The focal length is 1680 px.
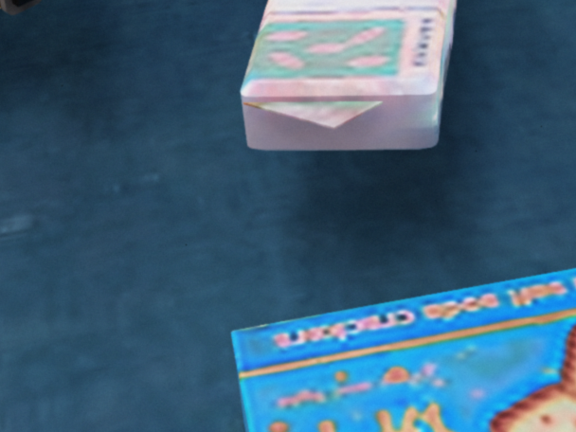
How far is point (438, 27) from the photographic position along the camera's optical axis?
0.705 metres

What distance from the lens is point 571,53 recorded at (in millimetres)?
854

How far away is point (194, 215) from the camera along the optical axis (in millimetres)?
776

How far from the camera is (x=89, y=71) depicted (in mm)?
880

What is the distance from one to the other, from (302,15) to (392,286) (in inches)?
4.84

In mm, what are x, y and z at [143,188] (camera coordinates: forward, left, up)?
(796, 69, 13)

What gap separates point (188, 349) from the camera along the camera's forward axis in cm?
70.5

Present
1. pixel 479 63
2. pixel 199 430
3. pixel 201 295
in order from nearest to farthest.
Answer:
pixel 199 430 → pixel 201 295 → pixel 479 63

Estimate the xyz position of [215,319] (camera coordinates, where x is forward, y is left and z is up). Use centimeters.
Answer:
(71.8, 3.1, -4.4)

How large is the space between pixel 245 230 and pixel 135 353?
90 mm

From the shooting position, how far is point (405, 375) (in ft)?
1.993

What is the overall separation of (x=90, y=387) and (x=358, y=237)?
14.2cm

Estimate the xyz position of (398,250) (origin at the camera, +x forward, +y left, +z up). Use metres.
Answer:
(0.744, -0.049, -0.015)

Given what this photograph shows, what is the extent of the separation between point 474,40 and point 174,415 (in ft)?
0.974

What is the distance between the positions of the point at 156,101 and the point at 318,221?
13.4 centimetres

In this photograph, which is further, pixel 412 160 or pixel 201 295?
pixel 412 160

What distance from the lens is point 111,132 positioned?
83.5cm

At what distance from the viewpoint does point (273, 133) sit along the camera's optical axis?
69.4cm

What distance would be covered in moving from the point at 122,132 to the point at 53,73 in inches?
2.82

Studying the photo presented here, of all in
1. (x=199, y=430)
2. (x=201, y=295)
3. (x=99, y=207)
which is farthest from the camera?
(x=99, y=207)

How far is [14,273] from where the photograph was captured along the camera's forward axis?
2.475 ft

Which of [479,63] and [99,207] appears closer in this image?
[99,207]
